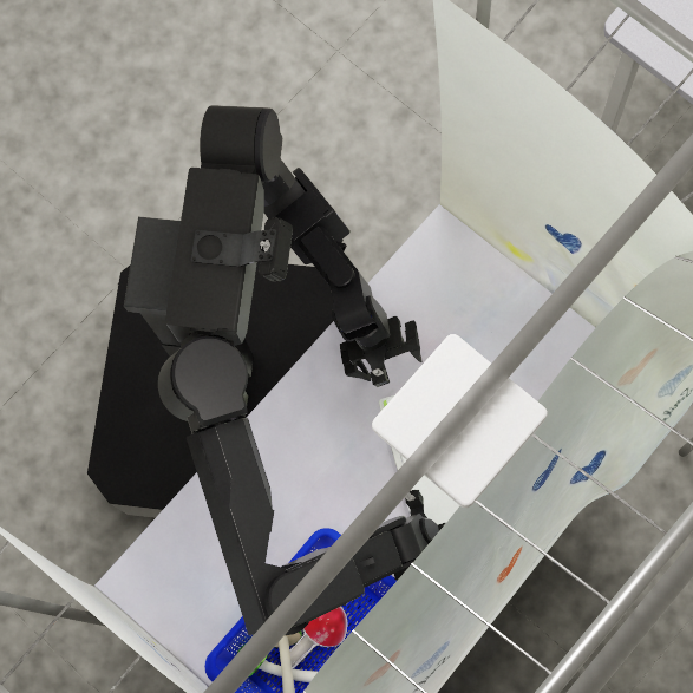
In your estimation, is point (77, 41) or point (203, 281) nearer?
point (203, 281)

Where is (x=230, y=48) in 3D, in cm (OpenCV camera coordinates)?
(-30.6, -78.7, 373.1)

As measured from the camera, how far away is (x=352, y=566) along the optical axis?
86.90 inches

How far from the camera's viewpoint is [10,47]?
148.19 inches

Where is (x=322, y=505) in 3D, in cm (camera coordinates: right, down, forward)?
(-4.5, 30.3, 269.0)

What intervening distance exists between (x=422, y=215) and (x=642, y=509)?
0.915m

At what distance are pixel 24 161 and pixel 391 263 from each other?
1325 mm

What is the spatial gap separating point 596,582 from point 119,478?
45.24 inches

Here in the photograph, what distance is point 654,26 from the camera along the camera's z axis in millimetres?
1834

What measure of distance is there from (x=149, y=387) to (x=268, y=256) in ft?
3.923

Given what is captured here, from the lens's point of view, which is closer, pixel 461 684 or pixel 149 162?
pixel 461 684

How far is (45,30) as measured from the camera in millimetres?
3771

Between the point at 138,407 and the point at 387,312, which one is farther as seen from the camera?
the point at 138,407

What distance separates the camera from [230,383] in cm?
217.2

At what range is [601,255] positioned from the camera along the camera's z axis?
4.547 ft

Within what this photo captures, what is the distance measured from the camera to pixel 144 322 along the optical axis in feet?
10.837

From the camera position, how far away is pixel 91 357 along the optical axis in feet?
11.650
